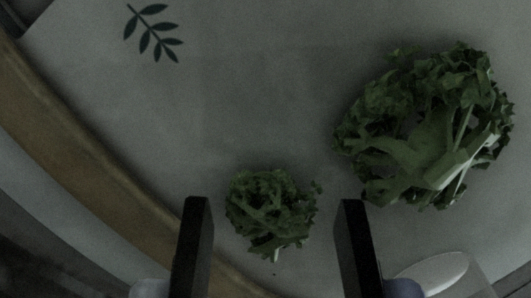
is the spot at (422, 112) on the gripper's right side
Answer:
yes
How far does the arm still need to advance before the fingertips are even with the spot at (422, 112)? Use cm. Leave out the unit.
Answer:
1.4
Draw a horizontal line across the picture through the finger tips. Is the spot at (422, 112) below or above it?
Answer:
above
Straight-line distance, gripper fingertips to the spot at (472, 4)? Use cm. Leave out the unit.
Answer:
8.9
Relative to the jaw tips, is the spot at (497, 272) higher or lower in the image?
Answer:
lower
